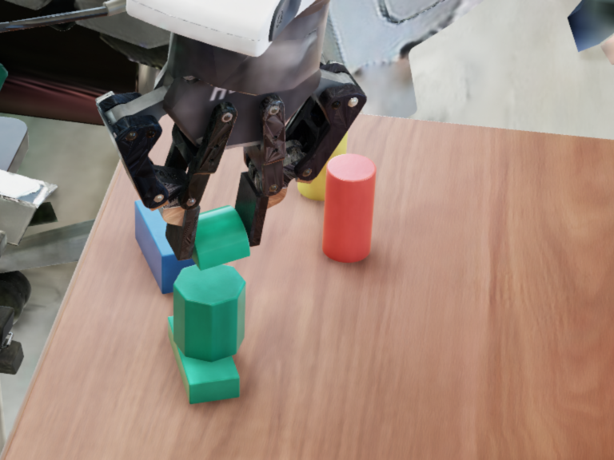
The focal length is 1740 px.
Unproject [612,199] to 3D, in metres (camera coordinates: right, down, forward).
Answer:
(0.197, -0.020, 1.126)

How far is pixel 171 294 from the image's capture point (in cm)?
102.9

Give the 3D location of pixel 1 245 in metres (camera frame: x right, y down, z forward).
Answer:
(-0.191, 0.010, 1.086)

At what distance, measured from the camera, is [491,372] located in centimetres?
98.3

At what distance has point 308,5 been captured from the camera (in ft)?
2.540

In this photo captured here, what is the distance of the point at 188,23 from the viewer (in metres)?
0.735

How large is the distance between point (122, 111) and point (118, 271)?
0.225 m

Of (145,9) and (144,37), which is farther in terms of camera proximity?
(144,37)

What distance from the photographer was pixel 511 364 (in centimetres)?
98.9

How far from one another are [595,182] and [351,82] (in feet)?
1.013

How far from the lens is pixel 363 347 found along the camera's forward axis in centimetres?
99.6

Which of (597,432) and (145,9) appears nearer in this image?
(145,9)

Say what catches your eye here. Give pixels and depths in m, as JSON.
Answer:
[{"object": "green octagonal block", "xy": [221, 319], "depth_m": 0.942}]

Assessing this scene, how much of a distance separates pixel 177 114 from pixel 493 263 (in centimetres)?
29.7

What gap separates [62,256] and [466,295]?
1.151 meters

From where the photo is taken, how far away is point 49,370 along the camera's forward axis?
97.0cm

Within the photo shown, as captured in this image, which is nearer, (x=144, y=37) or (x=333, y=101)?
(x=333, y=101)

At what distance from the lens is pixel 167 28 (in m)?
0.742
